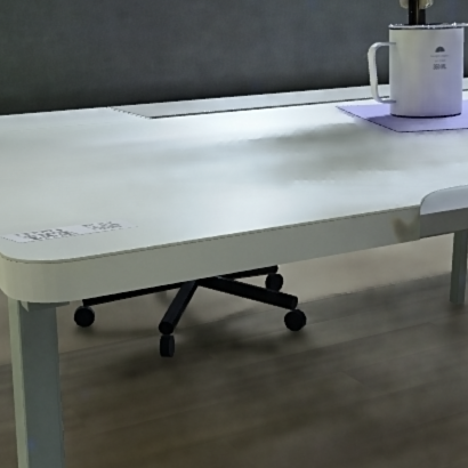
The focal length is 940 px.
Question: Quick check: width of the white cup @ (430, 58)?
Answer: 0.107 metres.

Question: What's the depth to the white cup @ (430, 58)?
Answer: 1.048 metres.

